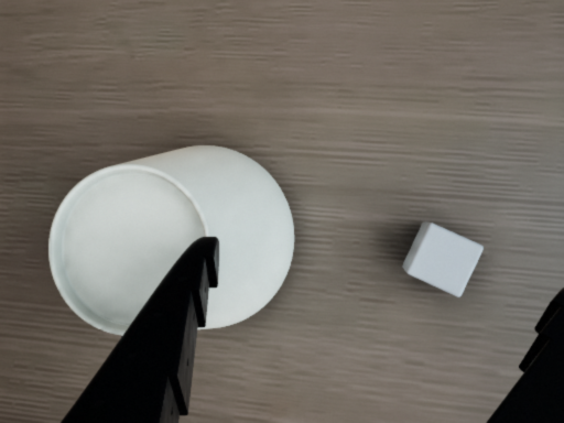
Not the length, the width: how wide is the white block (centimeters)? 2.4 cm
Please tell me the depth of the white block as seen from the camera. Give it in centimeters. 18.2 cm
